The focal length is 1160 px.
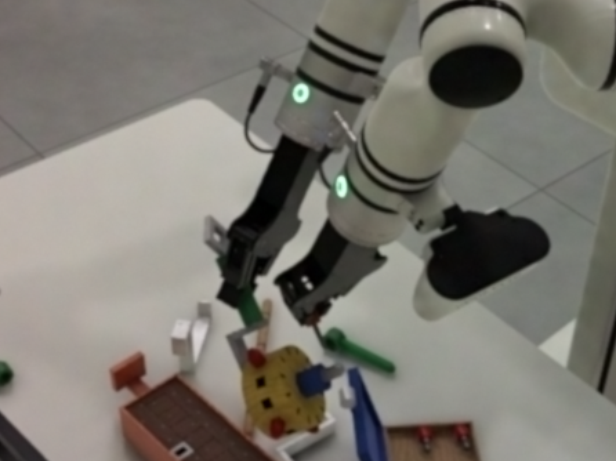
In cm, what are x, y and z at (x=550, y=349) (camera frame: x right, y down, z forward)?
(37.2, 18.3, 176.4)

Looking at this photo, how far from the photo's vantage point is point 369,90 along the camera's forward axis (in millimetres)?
857

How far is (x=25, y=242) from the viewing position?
1.283m

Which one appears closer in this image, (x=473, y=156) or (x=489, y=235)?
(x=489, y=235)

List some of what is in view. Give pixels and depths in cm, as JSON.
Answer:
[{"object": "bracket", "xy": [187, 351], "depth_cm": 109.2}, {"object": "yellow cylinder", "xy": [292, 373], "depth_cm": 91.7}]

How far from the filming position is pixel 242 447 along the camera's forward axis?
1016mm

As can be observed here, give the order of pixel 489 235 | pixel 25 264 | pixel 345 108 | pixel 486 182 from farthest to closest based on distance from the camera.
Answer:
1. pixel 486 182
2. pixel 25 264
3. pixel 345 108
4. pixel 489 235

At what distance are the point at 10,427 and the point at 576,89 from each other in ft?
1.855

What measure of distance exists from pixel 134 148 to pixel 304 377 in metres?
0.586

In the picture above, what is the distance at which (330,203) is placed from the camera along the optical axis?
0.776 meters

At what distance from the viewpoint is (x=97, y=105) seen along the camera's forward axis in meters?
2.813

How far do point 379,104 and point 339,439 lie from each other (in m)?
0.461

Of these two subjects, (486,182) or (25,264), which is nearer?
(25,264)

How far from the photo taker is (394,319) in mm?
1192

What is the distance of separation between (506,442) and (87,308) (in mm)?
446

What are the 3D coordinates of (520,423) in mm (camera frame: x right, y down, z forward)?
(200, 182, 1085)

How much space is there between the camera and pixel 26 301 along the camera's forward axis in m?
1.210

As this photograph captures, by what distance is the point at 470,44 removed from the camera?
603 millimetres
